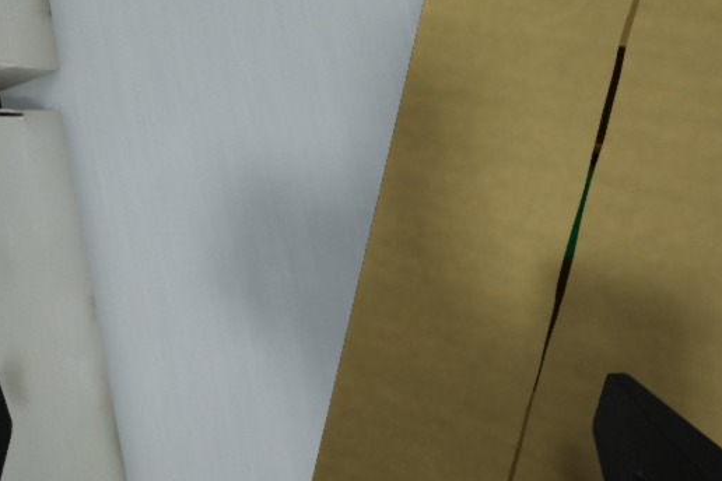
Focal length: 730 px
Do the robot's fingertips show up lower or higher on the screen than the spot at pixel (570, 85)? lower
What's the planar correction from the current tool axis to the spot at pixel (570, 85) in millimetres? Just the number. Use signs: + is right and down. [+67, -17]
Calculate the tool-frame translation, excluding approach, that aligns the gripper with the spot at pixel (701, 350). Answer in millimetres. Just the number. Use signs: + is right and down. [+94, +32]
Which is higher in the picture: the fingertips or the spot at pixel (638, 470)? the fingertips
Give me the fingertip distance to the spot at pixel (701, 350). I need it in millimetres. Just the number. 107
